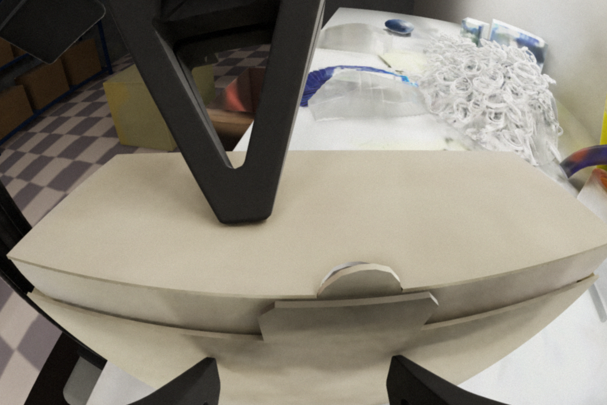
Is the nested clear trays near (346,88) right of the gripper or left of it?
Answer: Right.
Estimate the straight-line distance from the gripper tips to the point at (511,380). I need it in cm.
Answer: 23.3 cm.
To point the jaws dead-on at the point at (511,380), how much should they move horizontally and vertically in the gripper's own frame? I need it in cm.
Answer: Right: 18.3 cm, then down: 12.6 cm.
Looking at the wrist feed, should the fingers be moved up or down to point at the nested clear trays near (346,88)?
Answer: Up.
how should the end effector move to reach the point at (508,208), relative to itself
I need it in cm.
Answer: Right: 7.1 cm, then up: 5.0 cm, then forward: 1.2 cm.
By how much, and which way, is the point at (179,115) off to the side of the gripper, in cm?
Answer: Left: 3.4 cm.
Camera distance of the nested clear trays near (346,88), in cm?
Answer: 47.2 cm.
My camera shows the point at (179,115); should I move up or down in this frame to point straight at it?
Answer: Up.
